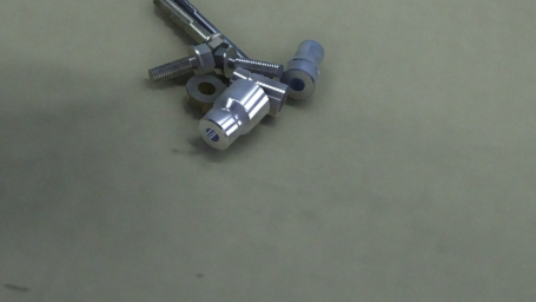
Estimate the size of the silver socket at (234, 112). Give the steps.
True size ≈ 2.8 cm
Edge pixels: (206, 141), (260, 87)
Size in the image = √((260 - 206)² + (141 - 87)²) = 76 px
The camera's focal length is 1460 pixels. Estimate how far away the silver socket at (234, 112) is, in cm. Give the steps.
Distance from the camera = focal length × true size / size in the image = 1460 × 2.8 / 76 = 53.8 cm
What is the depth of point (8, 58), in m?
0.541
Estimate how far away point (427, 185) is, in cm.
53.5
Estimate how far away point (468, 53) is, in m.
0.598
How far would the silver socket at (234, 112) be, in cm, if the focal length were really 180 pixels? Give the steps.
Distance from the camera = focal length × true size / size in the image = 180 × 2.8 / 76 = 6.6 cm
